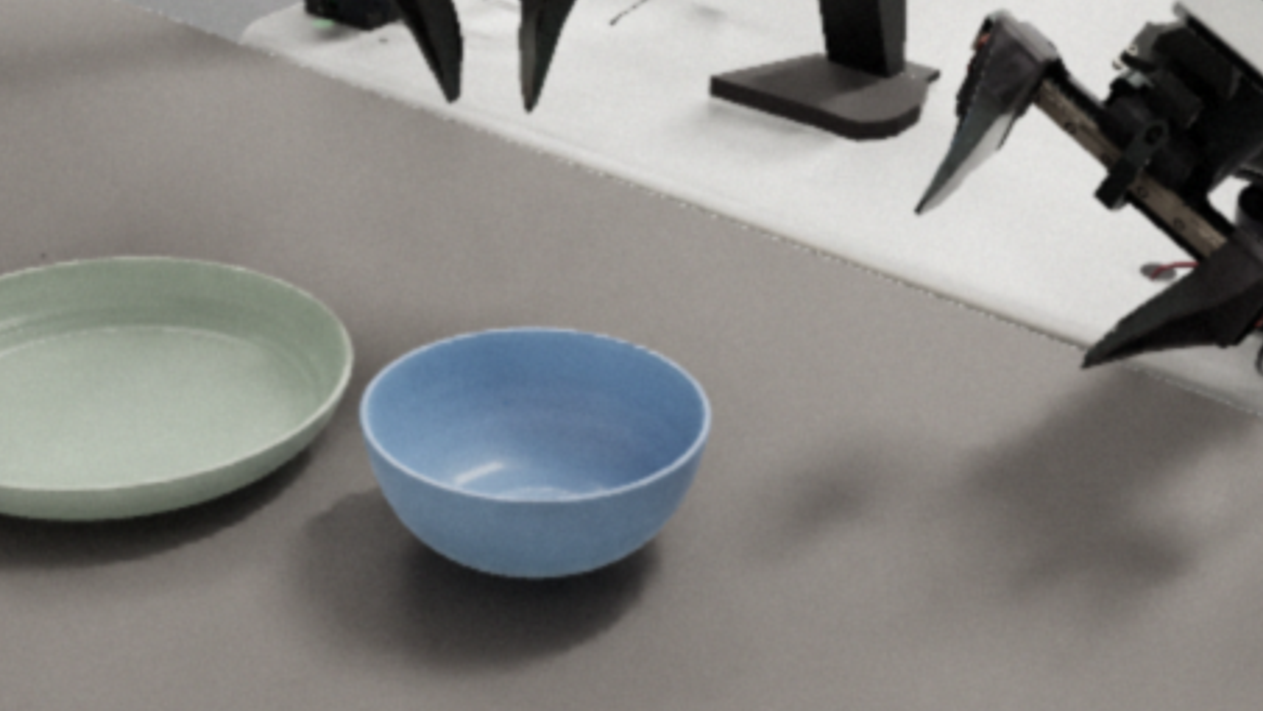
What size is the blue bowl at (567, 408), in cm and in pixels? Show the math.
True span ≈ 12.4 cm
Opposite edges: (368, 453), (701, 453)
Span in the image = 701 − 368 = 333 px
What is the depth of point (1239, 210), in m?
1.057
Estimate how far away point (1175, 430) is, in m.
0.992
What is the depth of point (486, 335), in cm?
90.9
